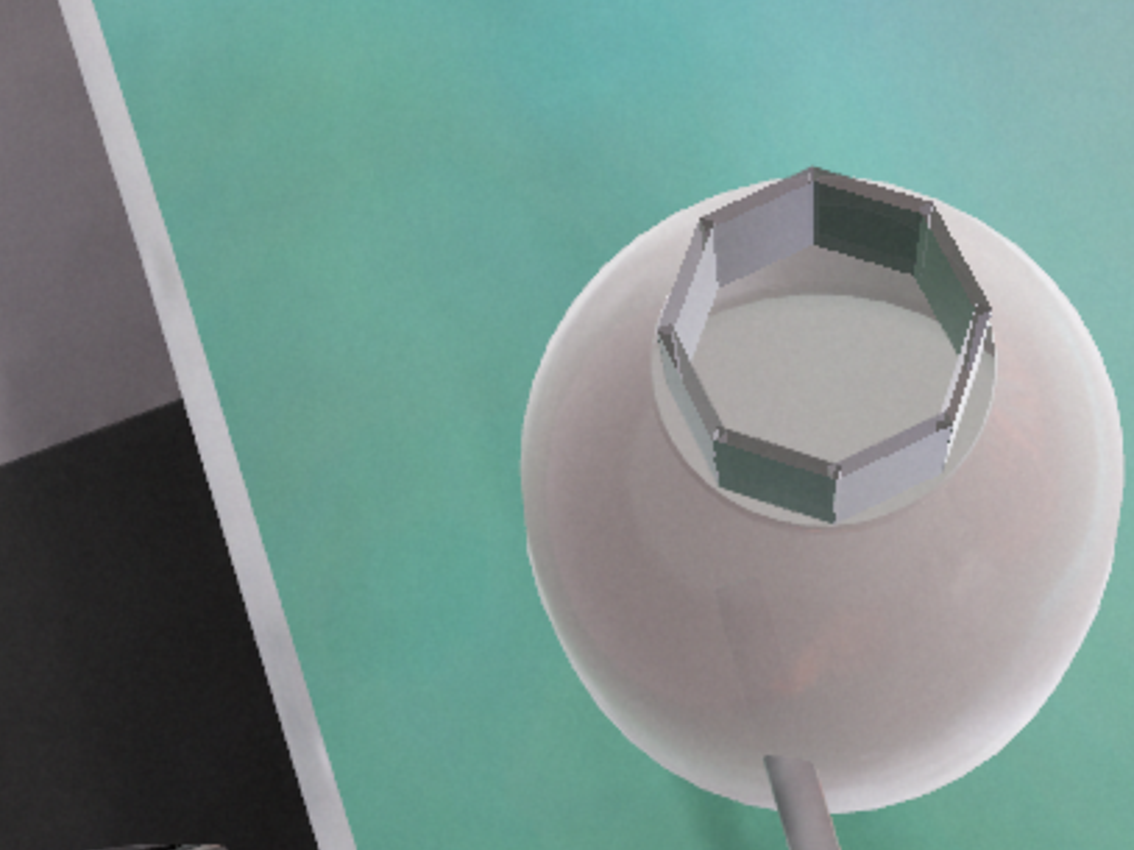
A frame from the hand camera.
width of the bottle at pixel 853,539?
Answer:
Just about 6 cm.
